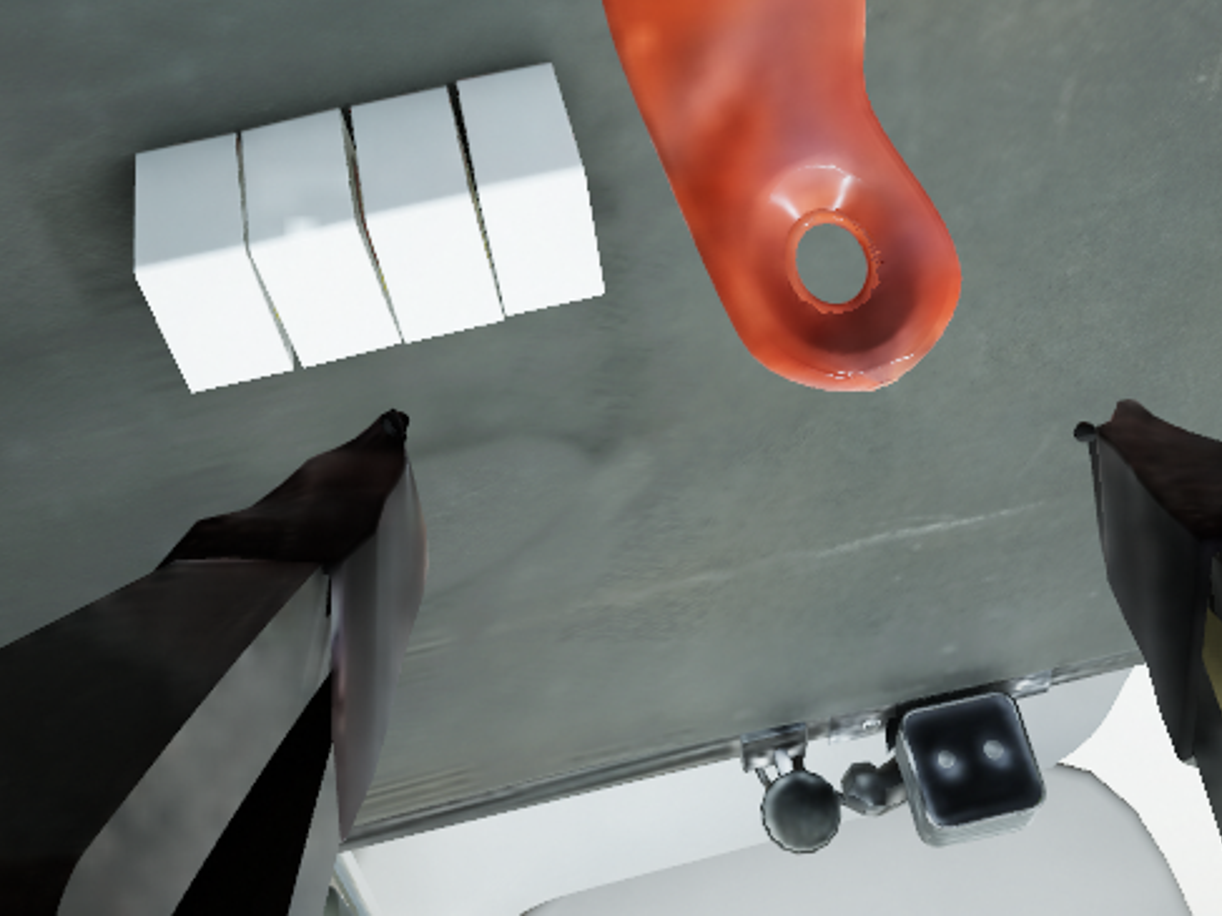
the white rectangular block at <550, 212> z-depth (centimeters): 33
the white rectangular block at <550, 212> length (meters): 0.05
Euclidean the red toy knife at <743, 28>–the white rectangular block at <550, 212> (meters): 0.15
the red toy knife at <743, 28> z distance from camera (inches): 7
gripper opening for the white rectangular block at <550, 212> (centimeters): 2
